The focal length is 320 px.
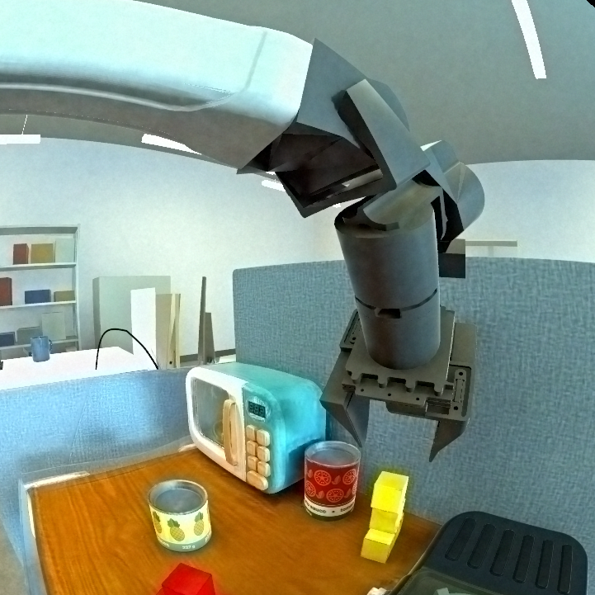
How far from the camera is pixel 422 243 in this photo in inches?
6.05

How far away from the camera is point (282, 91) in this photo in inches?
4.29

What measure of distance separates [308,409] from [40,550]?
375 millimetres

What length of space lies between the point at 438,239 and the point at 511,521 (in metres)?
0.299

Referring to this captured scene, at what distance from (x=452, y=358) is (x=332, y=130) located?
19.0 centimetres

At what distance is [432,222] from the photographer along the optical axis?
6.09 inches

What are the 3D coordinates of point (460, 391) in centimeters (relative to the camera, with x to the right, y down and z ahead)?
(11.6, 6.2, 19.7)

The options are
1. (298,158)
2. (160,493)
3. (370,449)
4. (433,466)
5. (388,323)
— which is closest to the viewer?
(298,158)

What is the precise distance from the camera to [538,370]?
241mm

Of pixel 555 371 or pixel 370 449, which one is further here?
pixel 370 449

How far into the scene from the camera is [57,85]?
82 mm

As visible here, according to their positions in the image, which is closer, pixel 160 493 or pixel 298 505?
pixel 160 493

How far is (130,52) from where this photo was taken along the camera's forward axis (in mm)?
86

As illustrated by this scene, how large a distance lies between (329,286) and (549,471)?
35.0 cm

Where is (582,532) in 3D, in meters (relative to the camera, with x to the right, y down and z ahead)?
(0.310, 0.225, 0.168)

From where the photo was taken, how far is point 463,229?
185mm

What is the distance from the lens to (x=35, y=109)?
0.091 meters

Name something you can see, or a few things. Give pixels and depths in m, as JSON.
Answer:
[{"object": "yellow rectangular block", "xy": [372, 547], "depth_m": 0.240}, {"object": "tomato sauce can", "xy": [322, 482], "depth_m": 0.311}]
